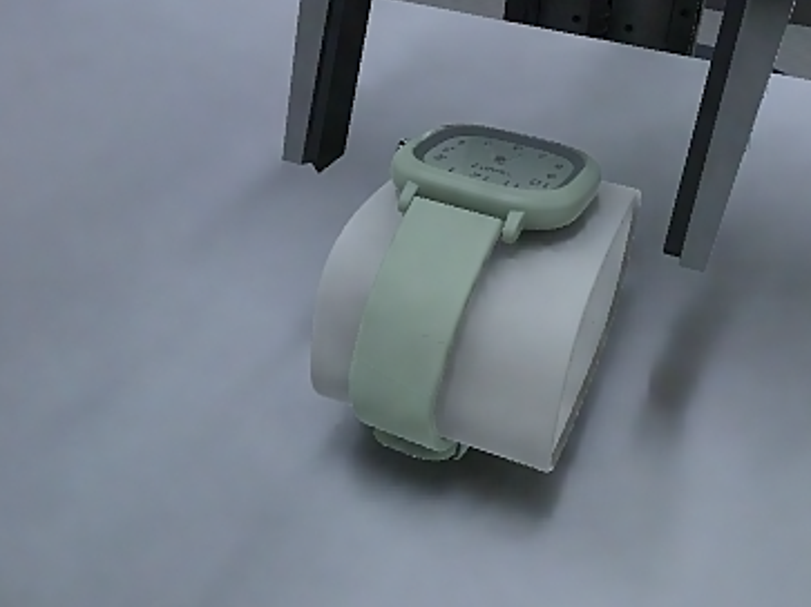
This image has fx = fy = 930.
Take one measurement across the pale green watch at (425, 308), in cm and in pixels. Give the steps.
True size ≈ 6.1 cm
Opposite edges: (368, 423), (515, 132)
Size in the image = sqrt((515 - 368)^2 + (423 - 132)^2) = 326 px
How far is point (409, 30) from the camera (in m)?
0.36
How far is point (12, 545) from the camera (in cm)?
15.3
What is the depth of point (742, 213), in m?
0.25
